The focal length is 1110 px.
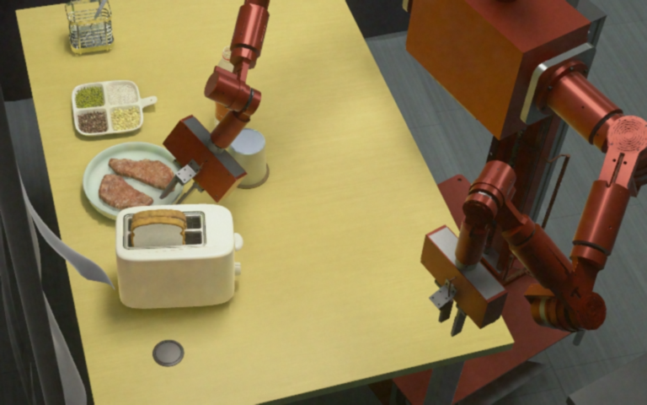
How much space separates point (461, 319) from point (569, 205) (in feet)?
5.266

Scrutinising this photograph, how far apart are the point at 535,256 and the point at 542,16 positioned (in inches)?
21.08

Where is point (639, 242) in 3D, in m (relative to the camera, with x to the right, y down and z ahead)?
(0.946, 0.120, 3.314)

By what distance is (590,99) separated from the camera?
1975 mm

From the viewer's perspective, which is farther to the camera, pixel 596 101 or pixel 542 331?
pixel 542 331

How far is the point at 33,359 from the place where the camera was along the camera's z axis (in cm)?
290.5

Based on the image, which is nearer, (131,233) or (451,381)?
(131,233)

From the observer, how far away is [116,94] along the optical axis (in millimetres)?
2484

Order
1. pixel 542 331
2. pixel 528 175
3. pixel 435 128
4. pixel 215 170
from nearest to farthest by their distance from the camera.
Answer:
1. pixel 215 170
2. pixel 528 175
3. pixel 542 331
4. pixel 435 128

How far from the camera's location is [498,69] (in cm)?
205.1

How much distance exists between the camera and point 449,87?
2210 millimetres

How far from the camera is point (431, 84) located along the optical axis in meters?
3.695

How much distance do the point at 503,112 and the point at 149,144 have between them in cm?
76.3

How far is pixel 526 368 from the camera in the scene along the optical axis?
112.30 inches

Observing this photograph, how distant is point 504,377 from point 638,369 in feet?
2.214

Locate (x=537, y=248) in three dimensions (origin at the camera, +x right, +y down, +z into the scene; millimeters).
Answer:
(333, 71, 1718)

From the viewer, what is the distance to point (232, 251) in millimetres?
2041

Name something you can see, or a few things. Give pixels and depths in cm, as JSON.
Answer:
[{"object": "white divided tray", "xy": [82, 110], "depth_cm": 243.6}, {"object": "bread slice", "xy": [156, 232], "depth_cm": 201.3}, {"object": "metal wire basket", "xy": [100, 38], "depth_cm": 255.5}, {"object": "brown steak", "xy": [152, 172], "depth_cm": 233.2}, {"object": "white toaster", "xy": [144, 286], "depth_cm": 206.1}]
